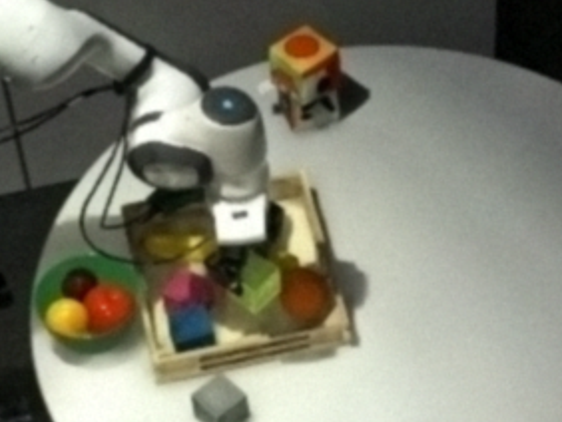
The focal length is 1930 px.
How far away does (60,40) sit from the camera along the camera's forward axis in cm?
232.2

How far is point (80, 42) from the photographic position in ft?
7.724

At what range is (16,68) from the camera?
2.313 metres

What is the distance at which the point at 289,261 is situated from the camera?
277.4 centimetres

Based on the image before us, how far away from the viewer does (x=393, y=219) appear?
288.4cm

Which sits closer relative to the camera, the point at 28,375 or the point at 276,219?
the point at 276,219

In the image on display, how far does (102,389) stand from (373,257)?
44.7 cm

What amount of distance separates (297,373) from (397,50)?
65.9 centimetres

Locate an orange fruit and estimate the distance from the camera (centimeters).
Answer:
(309, 301), 271.6 centimeters

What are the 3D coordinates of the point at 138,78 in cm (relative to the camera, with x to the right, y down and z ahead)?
(-18.5, -17.2, 249.9)

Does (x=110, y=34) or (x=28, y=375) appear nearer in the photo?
(x=110, y=34)

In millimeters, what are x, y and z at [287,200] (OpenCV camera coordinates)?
(10, -17, 2913)

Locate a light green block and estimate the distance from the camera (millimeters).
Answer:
(262, 287), 2656 millimeters

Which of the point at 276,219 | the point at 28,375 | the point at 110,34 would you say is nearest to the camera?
the point at 110,34

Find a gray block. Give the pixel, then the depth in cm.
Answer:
[214,403], 261.5 cm

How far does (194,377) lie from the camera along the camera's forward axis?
2708 mm

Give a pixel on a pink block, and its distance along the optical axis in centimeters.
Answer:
(196, 289), 274.6 centimeters

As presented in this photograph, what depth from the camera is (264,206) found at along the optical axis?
2495 millimetres

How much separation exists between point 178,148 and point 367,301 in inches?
19.16

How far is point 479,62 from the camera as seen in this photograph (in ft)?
10.144

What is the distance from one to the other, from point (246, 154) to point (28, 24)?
33.0 cm
